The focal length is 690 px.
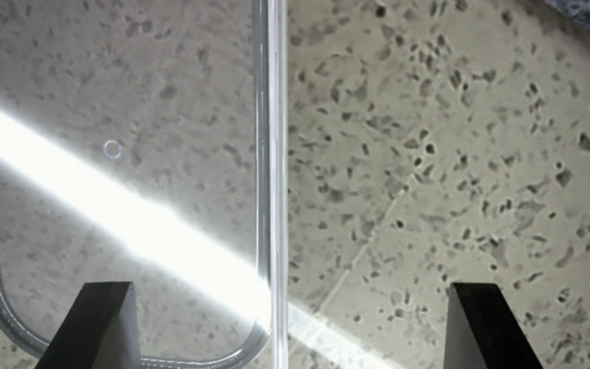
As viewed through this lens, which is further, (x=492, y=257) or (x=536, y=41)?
(x=492, y=257)

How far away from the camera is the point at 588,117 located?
7.43 inches

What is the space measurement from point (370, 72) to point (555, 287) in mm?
84

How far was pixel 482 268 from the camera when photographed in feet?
0.683

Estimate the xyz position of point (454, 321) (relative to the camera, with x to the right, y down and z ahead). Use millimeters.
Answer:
(24, 21, 105)

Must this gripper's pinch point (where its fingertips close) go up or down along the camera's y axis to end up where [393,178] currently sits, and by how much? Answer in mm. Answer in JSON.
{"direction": "up", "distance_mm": 25}

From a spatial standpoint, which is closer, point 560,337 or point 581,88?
point 581,88

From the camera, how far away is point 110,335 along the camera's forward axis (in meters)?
0.094

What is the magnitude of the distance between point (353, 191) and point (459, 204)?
0.103 feet

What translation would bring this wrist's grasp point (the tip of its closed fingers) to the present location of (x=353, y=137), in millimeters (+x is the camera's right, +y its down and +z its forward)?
(18, -37, 87)

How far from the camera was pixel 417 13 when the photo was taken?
18.8 cm

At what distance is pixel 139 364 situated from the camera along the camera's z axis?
0.369 feet

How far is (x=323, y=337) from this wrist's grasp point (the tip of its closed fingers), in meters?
0.114

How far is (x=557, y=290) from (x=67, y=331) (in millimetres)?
157

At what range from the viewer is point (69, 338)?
92 mm

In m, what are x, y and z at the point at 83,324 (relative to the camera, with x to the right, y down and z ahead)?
(-0.029, 0.019, 0.096)

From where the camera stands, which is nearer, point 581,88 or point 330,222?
point 581,88

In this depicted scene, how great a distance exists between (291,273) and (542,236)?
0.077m

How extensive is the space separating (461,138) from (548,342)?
0.230 ft

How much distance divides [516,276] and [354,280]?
0.049 m

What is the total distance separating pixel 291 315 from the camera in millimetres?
225

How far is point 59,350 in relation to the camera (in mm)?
90

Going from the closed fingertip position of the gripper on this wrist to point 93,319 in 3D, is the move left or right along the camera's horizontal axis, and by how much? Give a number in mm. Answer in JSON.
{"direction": "left", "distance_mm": 27}

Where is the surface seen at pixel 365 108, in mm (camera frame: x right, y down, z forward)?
(20, -22, 199)

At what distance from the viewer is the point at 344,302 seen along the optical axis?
22.0 cm
